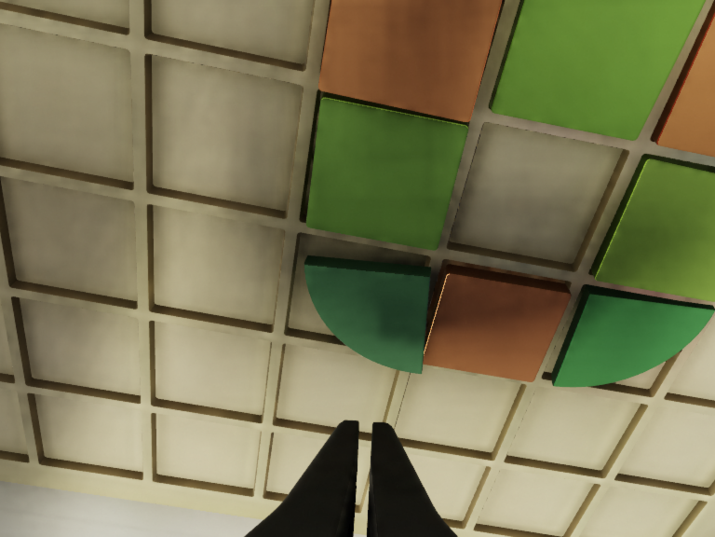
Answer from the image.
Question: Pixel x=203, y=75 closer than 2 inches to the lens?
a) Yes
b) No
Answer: b) No

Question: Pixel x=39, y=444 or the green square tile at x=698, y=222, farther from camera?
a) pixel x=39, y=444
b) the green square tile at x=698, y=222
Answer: a) pixel x=39, y=444

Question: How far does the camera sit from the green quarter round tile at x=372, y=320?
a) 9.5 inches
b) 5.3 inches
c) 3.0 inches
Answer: b) 5.3 inches

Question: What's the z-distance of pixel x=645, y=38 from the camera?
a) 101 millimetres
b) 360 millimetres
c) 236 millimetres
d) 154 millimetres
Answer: a) 101 millimetres

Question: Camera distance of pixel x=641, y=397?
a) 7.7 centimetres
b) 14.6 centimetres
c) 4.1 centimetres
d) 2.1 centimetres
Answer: b) 14.6 centimetres

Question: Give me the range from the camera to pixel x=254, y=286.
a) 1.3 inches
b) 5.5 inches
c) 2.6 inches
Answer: b) 5.5 inches

